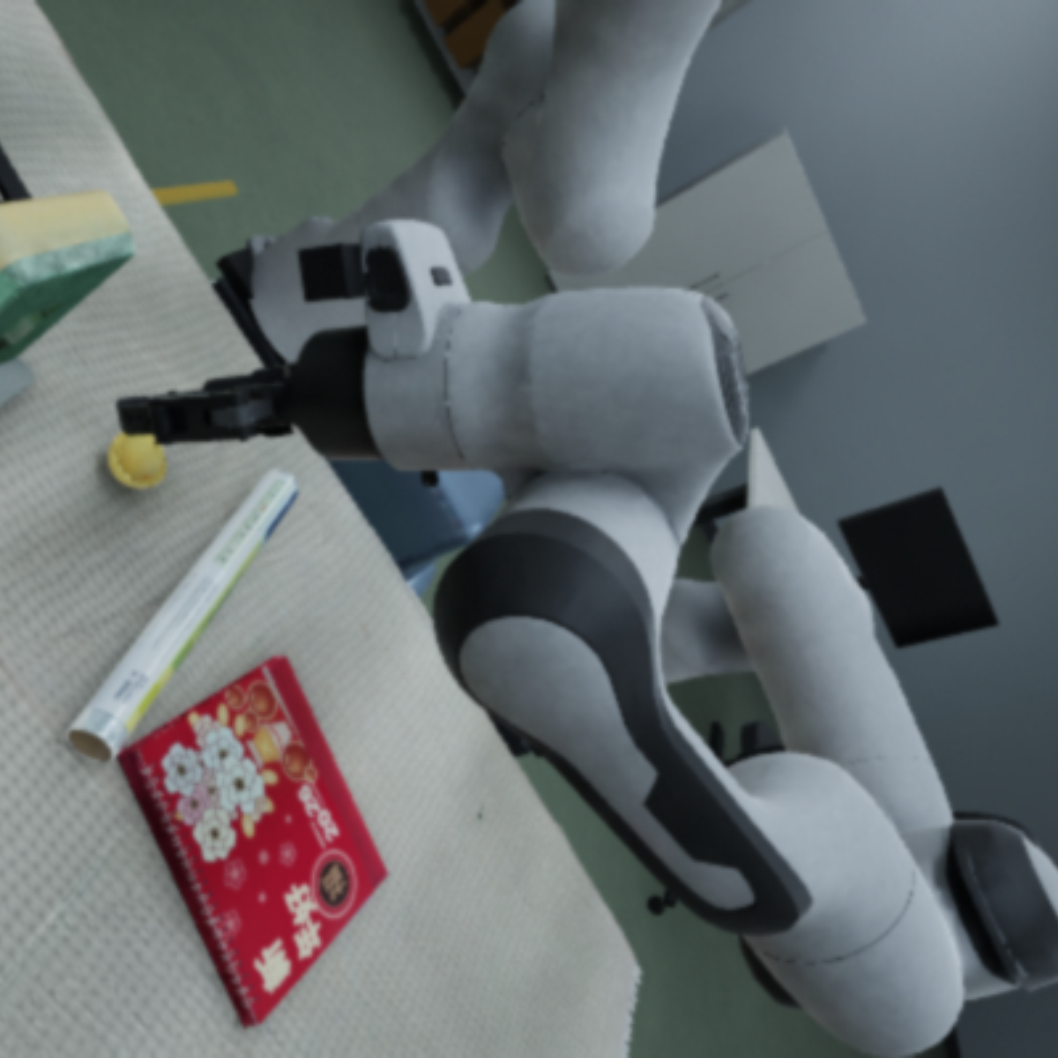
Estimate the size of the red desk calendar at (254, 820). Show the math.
Real size ≈ 20.8 cm
Edge pixels: (199, 703), (319, 957)
Size in the image = √((319 - 199)² + (957 - 703)²) = 281 px
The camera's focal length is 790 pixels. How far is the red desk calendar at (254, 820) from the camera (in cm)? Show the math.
Distance from the camera = focal length × real size / size in the image = 790 × 20.8 / 281 = 58.5 cm
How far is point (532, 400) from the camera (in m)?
0.365
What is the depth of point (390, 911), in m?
0.686
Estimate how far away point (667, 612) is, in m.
0.838
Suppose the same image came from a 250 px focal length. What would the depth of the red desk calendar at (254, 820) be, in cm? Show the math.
Distance from the camera = focal length × real size / size in the image = 250 × 20.8 / 281 = 18.5 cm
